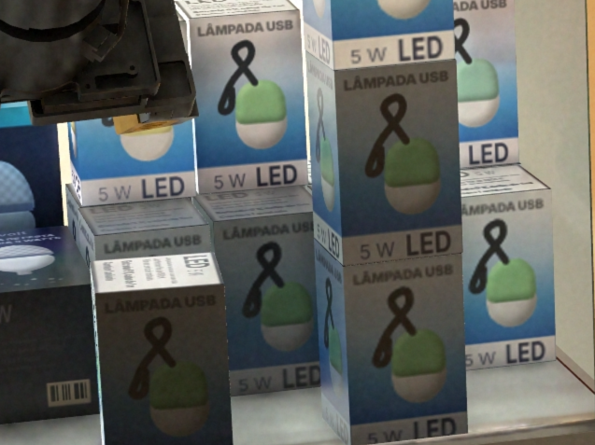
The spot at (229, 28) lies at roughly 1.49 m from the camera.
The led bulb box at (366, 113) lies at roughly 1.34 m from the camera.
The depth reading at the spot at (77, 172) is 1.50 m.
